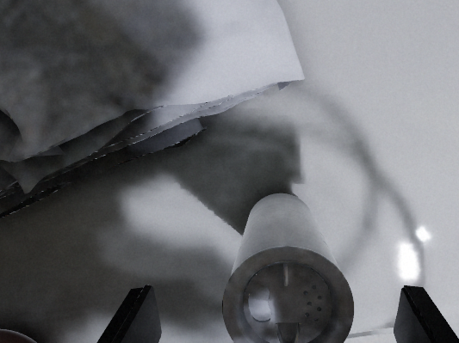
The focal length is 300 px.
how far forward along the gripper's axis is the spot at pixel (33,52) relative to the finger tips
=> The remaining forward travel before the fingers are even with the spot at pixel (33,52) is 3.6 centimeters.
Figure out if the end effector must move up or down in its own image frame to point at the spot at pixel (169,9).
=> The gripper, to aim squarely at the spot at pixel (169,9), must move in the image up.
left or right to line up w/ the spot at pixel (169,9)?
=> To line up with the spot at pixel (169,9), the gripper must shift left.
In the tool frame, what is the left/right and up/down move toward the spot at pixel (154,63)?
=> To line the gripper up with the spot at pixel (154,63) in its own frame, it should move 5.1 centimeters to the left and 7.6 centimeters up.
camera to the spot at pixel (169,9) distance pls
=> The spot at pixel (169,9) sits 12.7 centimeters from the camera.
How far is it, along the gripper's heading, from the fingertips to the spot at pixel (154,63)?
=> The gripper's remaining advance to be level with the spot at pixel (154,63) is 4.6 centimeters.
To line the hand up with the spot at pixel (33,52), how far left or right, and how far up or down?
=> Lining the jaws up with the spot at pixel (33,52) requires a translation of 9.3 centimeters to the left and 8.0 centimeters up.
